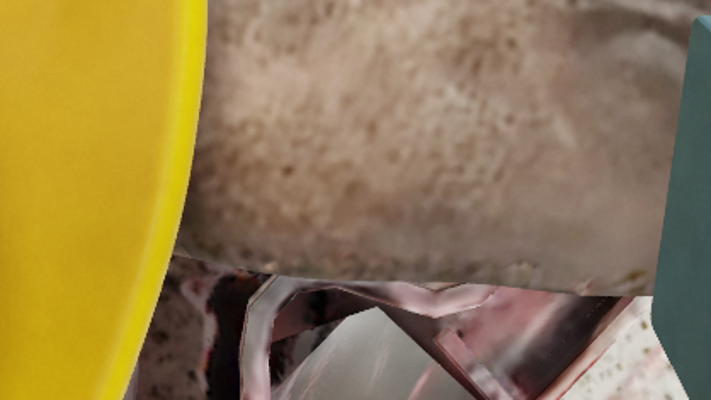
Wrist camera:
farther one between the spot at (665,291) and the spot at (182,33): spot at (182,33)
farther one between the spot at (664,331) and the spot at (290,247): spot at (290,247)
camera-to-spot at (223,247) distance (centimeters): 12
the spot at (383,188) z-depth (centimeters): 12
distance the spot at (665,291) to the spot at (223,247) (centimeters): 5
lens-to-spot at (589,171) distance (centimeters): 12
